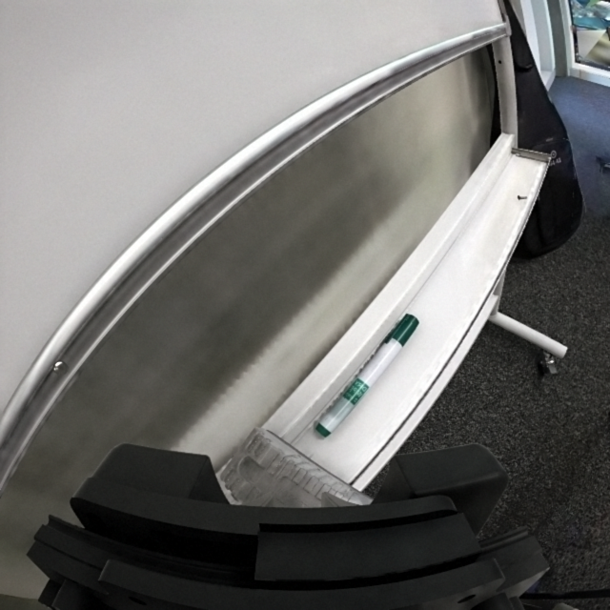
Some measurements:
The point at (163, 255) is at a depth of 11.0 cm.
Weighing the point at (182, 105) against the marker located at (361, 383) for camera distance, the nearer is the point at (182, 105).
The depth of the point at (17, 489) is 32.0 cm.
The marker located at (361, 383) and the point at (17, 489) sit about 69.9 cm from each other.
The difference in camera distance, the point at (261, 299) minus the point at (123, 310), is 46.7 cm.
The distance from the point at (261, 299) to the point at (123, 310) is 46.7 cm.
